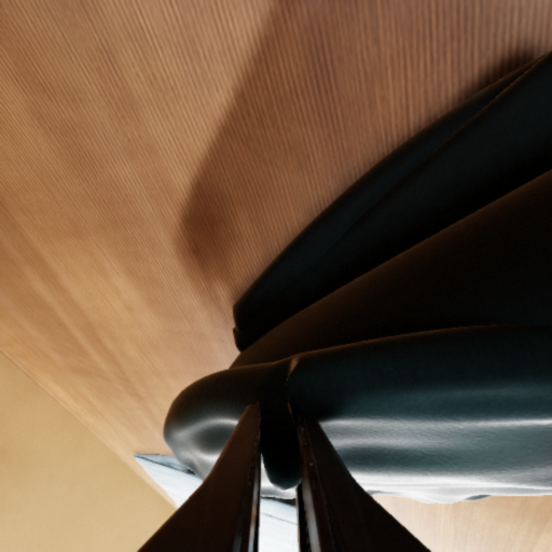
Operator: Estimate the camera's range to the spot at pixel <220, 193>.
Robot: 15.9cm
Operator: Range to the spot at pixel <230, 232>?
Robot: 17.2cm
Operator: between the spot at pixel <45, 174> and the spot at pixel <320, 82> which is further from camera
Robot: the spot at pixel <45, 174>
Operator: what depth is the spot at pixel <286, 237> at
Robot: 16.7cm
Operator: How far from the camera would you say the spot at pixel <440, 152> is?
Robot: 10.9cm
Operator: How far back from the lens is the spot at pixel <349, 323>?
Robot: 10.8cm
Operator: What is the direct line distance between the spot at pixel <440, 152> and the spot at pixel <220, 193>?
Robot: 10.0cm
